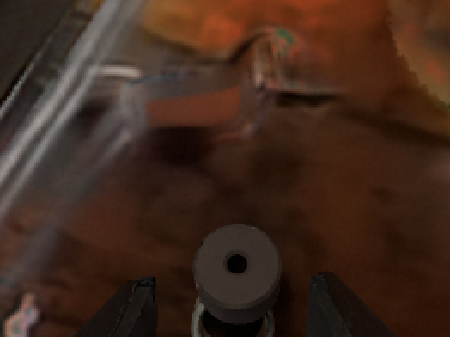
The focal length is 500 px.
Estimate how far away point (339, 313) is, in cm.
7.4
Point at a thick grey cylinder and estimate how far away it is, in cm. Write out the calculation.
Position in the image: (215, 260)
Edges: (237, 223), (237, 324)
Span in the image = 324 - 223 = 101 px
True span ≈ 1.9 cm
Depth = focal length · true span / span in the image = 500 · 1.9 / 101 = 9.4 cm
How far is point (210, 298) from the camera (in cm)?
9.4
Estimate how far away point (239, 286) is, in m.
0.10
